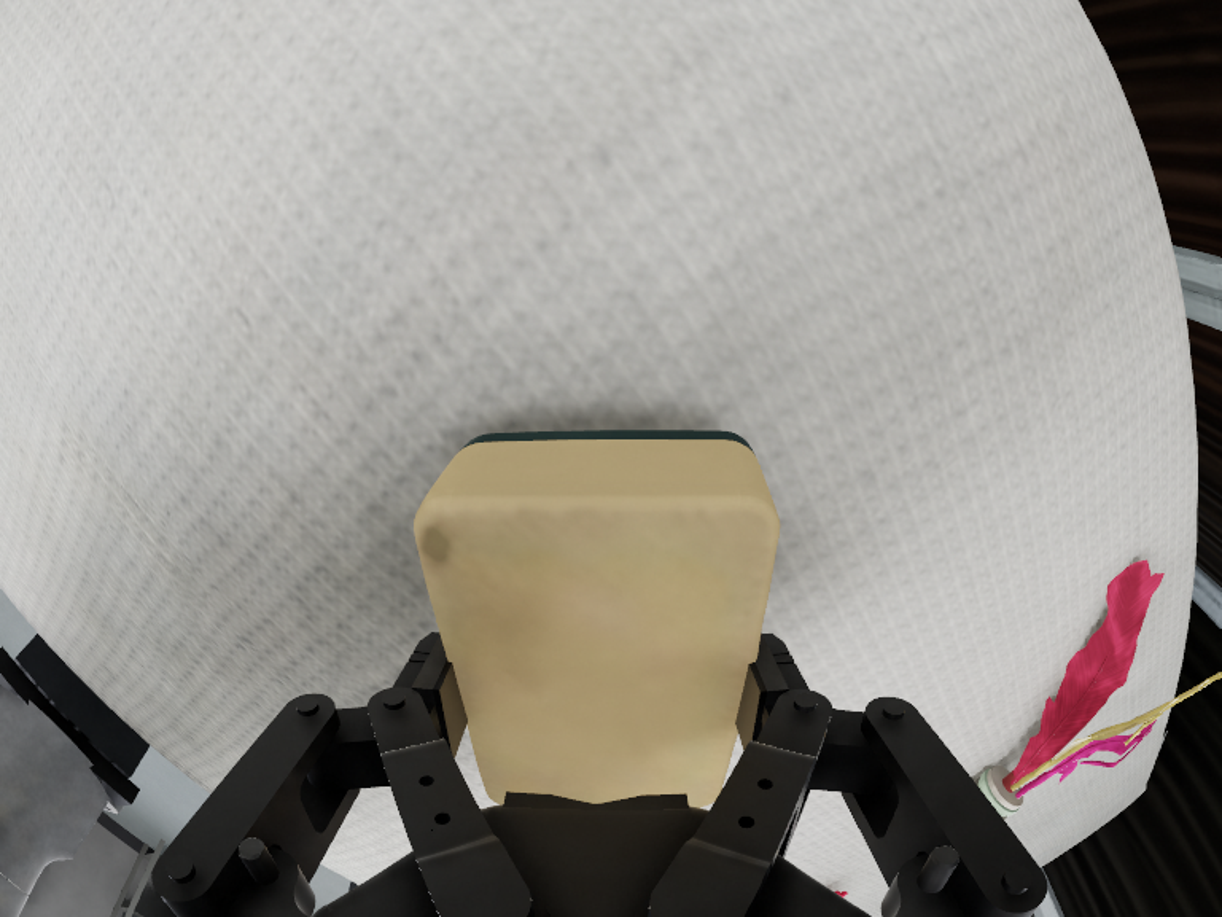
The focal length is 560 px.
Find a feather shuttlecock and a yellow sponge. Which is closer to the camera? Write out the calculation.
Feather shuttlecock: pixel (1105, 667), depth: about 20.1 cm
Yellow sponge: pixel (565, 685), depth: about 12.3 cm
Comparison: 12.3 < 20.1
Closer to the camera: yellow sponge
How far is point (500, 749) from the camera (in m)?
0.134
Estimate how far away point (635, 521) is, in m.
0.104
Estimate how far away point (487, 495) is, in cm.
10.3
